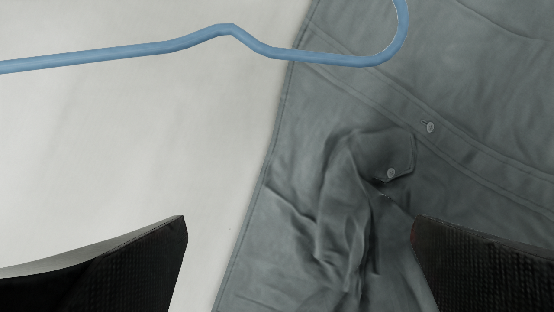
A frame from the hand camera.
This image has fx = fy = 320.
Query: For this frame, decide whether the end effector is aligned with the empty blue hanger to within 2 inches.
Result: no
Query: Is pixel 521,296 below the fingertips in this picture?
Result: Yes.
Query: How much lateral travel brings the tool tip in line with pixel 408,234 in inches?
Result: For pixel 408,234: 4.4 inches right.
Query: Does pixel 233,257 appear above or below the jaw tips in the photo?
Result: In the photo, pixel 233,257 is below the jaw tips.
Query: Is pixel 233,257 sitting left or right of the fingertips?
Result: The answer is left.
